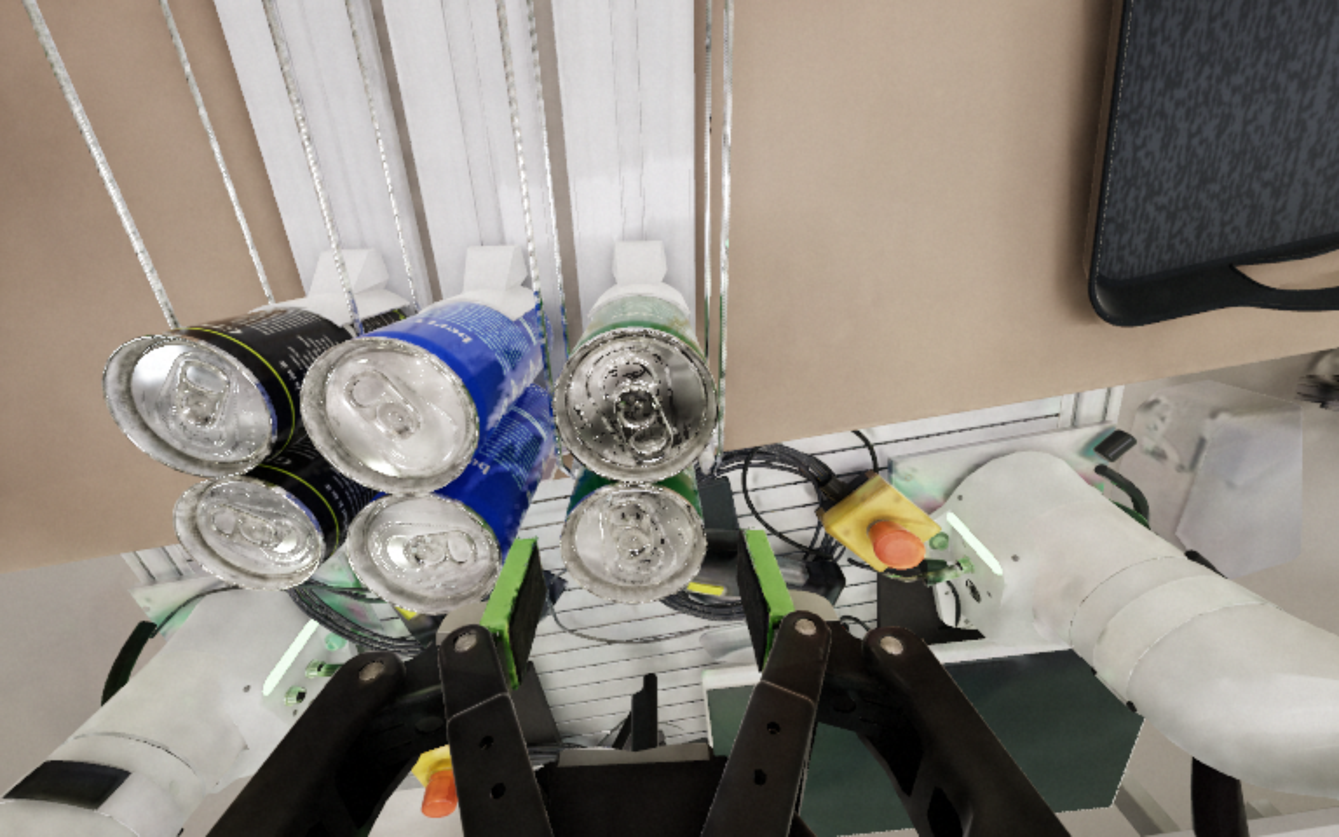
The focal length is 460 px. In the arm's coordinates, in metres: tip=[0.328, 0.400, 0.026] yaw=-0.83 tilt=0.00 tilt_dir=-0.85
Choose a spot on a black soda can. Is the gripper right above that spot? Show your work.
Black soda can: pixel (164, 384)
Going straight down, the gripper lands at: (641, 540)
Error right in the picture ~ -0.158 m
Error up in the picture ~ 0.059 m
Picture right, in the arm's axes = (cos(yaw), sin(yaw)) = (cos(-0.83), sin(-0.83)) = (0.675, -0.738)
Picture up, in the arm's axes = (-sin(yaw), cos(yaw)) = (0.738, 0.675)
Move = error right * picture right + error up * picture up = -0.158 * (0.675, -0.738) + 0.059 * (0.738, 0.675) = (-0.063, 0.156) m
New position = tip + move = (0.328, 0.400) + (-0.063, 0.156) = (0.265, 0.556) m
Distance to move = sqrt((-0.063)**2 + 0.156**2) = 0.168 m
Lined up (within 0.02 m)? 0.168 >= 0.02, so no
